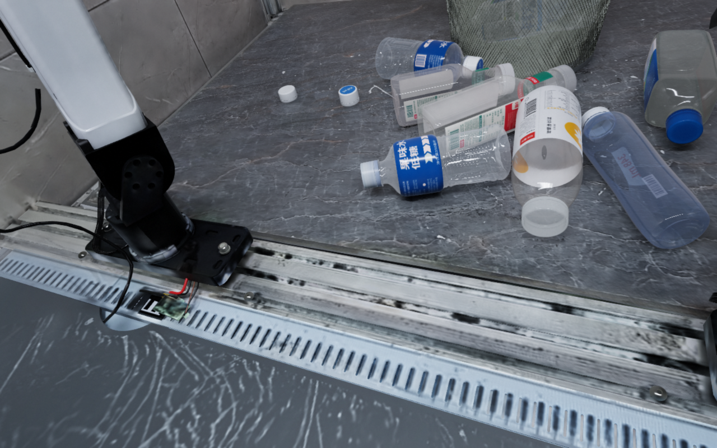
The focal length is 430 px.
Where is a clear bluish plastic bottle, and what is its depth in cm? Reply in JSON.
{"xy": [669, 199], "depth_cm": 36.3}
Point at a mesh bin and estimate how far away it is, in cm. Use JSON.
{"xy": [584, 57], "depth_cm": 60.1}
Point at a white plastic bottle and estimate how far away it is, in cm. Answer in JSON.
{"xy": [558, 168], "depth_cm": 39.7}
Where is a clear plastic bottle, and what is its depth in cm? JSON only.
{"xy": [682, 82], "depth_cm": 45.5}
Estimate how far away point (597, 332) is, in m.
0.347
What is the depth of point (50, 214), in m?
0.623
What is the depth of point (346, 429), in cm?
32.6
